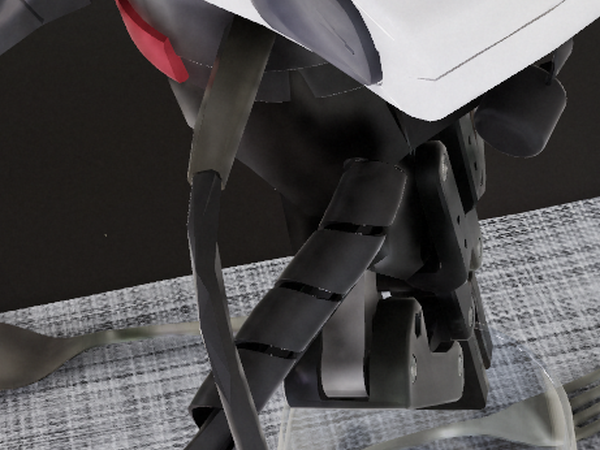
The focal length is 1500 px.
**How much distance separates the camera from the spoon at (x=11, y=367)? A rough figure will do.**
The spoon at (x=11, y=367) sits about 56cm away.

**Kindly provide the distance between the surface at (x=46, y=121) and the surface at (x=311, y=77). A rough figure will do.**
About 41cm apart.

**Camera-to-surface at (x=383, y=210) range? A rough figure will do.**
About 28cm.

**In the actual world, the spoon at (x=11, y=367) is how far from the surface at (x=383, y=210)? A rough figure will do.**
Best guess: 31cm.

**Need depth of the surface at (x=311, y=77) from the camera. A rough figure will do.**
Approximately 27cm.

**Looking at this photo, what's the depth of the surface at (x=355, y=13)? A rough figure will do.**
The camera is 21cm from the surface at (x=355, y=13).

